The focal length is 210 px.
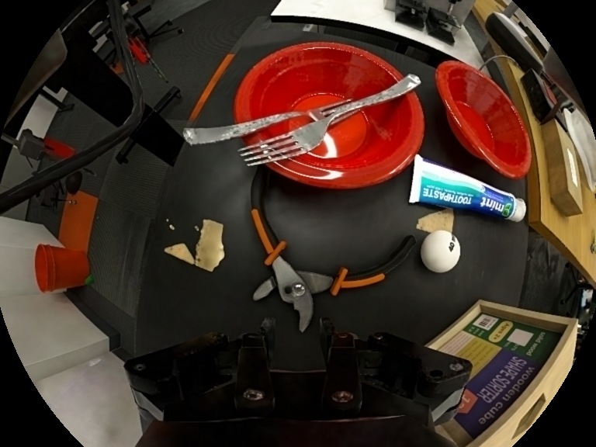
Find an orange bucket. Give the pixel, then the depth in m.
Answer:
(74,269), 0.809 m

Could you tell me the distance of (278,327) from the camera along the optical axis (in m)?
0.18

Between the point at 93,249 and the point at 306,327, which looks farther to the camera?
the point at 93,249

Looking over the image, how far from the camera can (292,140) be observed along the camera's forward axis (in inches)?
6.21

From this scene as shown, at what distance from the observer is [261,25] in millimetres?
1164

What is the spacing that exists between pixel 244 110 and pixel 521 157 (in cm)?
33.5

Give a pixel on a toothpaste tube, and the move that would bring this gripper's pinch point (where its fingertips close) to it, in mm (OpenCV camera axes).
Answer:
(438, 187), offset (140, -115, 34)

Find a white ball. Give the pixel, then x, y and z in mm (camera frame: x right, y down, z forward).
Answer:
(445, 244), at (127, 18, 152)

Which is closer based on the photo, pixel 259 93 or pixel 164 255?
pixel 259 93

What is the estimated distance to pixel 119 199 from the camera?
3.300 ft

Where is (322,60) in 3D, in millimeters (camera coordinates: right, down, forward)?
(27, -177, 185)

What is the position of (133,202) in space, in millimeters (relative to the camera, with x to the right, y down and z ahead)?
(-969, -121, 996)

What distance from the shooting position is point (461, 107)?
8.35 inches

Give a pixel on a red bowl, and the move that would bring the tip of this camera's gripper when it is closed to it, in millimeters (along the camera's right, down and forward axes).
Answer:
(486, 137), offset (272, -203, 60)

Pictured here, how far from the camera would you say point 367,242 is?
0.633 feet

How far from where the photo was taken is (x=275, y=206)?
200 millimetres

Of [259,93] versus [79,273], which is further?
[79,273]

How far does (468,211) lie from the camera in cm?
19.4

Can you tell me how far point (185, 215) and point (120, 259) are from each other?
4.023 ft

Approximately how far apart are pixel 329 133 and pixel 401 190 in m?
0.10

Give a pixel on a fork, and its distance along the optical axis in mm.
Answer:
[312, 132], 159 mm

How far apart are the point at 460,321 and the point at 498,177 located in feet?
0.66

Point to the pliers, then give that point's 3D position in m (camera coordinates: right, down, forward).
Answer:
(298, 281), at (0.000, 0.050, 0.179)
